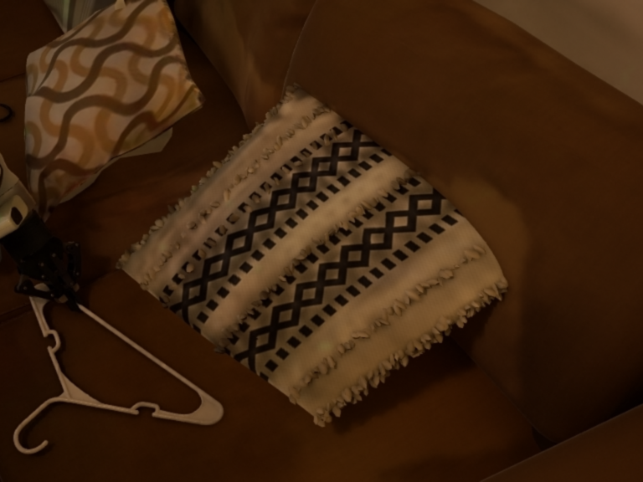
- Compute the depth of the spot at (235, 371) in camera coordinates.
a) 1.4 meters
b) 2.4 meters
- a) 1.4 meters
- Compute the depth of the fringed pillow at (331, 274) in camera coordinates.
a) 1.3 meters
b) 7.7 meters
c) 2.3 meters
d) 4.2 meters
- a) 1.3 meters
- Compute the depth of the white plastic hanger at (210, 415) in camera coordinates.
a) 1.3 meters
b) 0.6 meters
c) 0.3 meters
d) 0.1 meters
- a) 1.3 meters
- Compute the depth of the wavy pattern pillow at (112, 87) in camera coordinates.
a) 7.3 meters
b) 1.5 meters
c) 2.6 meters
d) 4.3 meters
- b) 1.5 meters
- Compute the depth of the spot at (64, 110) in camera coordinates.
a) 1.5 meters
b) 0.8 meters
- a) 1.5 meters
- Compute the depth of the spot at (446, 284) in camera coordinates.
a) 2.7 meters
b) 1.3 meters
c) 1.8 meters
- b) 1.3 meters
